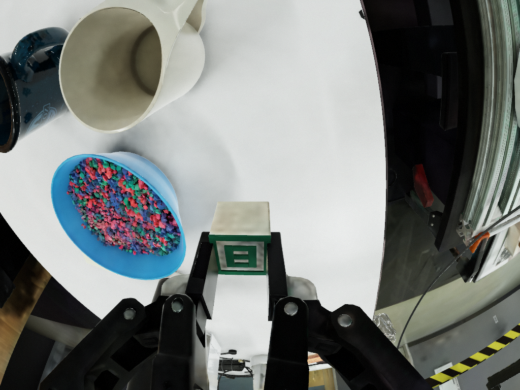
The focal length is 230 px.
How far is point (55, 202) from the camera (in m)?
0.199
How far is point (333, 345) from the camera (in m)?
0.067
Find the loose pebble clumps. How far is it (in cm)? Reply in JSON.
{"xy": [78, 181], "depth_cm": 20.4}
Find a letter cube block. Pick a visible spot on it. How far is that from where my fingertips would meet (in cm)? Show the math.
Where the fingertips would meet: pixel (242, 245), depth ≈ 11.7 cm
Letter cube block: pixel (231, 236), depth ≈ 10.2 cm
Forward = object depth - fingertip depth = 10.2 - 11.7 = -1.5 cm
Right of the fingertips ≈ -0.3 cm
Down from the fingertips ≈ -0.7 cm
Distance = sqrt(forward^2 + right^2 + down^2) = sqrt((-1.5)^2 + (-0.3)^2 + (-0.7)^2) = 1.7 cm
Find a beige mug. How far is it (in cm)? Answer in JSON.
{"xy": [105, 87], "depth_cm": 14.5}
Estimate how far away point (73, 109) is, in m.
0.110
